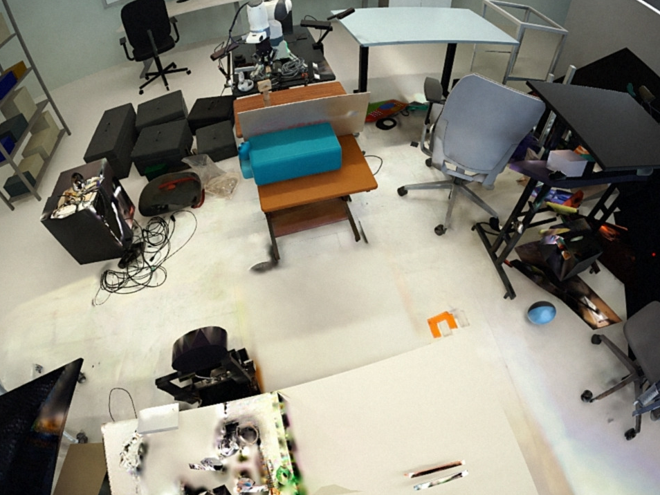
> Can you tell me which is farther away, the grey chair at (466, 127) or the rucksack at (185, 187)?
the rucksack
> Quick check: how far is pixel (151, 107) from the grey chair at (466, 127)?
8.5ft
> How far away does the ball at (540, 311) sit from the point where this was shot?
5.5ft
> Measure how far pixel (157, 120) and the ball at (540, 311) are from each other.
10.2ft
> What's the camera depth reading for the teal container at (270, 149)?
5.0ft
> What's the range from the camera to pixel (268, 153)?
4.9ft
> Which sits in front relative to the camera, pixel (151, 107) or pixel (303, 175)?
pixel (303, 175)
